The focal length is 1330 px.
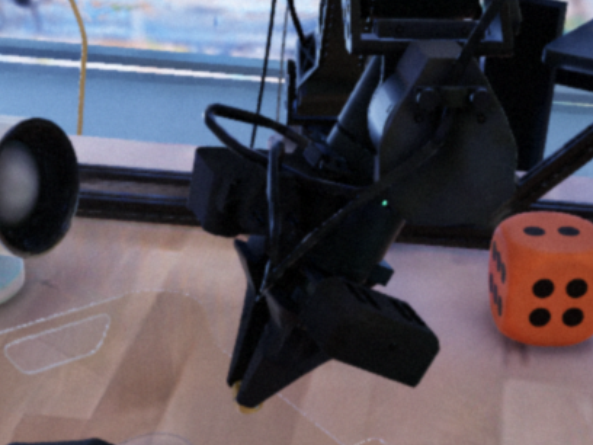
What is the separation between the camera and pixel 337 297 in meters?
0.620

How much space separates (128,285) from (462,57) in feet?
1.926

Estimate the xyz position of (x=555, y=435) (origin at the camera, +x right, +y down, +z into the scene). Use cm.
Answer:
(18.0, 14.7, 91.3)

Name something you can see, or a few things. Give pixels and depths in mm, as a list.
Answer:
- big orange die (526, 300): 995 mm

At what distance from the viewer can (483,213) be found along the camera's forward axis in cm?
58.8

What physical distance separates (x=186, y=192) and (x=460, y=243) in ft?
0.862

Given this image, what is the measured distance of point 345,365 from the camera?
0.989 meters

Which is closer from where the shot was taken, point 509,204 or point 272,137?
point 509,204

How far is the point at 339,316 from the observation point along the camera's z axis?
0.610m

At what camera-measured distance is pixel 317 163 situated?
658mm

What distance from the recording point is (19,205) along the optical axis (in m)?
1.016

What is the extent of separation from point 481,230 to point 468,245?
1.8 centimetres

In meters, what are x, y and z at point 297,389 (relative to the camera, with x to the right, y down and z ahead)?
(0.001, 0.121, 0.960)

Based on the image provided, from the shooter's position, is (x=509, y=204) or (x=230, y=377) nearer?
(x=230, y=377)

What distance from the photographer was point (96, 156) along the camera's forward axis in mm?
1333

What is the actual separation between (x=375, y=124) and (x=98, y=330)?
48.0 centimetres

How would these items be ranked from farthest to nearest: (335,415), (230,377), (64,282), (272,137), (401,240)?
(272,137), (401,240), (64,282), (335,415), (230,377)

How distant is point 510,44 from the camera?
0.623 m
